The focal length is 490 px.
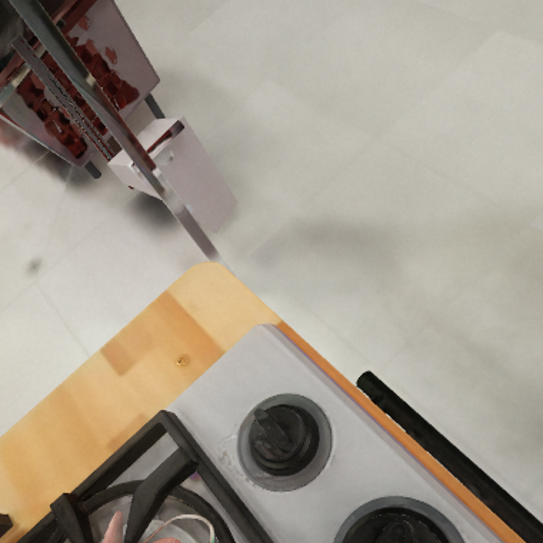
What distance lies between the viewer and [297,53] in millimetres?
1422

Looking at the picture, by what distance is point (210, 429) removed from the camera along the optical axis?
25.6 cm

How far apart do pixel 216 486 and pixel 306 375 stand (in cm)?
7.3

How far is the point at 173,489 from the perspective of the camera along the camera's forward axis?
0.760 feet

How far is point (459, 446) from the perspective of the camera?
735 mm

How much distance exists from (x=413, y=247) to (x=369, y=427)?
78.6cm

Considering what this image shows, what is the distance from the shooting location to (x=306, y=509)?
0.711ft

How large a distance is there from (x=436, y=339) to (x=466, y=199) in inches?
12.33

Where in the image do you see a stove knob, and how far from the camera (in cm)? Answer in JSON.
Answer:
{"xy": [290, 437], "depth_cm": 22.2}

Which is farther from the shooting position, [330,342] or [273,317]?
[330,342]

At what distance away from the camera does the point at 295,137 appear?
1.249m

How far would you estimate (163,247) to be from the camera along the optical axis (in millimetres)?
1189

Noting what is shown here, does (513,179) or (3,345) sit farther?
(3,345)

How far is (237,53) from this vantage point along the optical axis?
151.0 cm

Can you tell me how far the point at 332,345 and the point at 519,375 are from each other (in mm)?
327

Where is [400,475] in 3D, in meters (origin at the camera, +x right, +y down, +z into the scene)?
(0.061, 0.095, 0.212)

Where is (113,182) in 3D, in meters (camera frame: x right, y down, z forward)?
(-0.410, -0.219, 1.379)

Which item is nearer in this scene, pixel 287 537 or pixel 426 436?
pixel 287 537
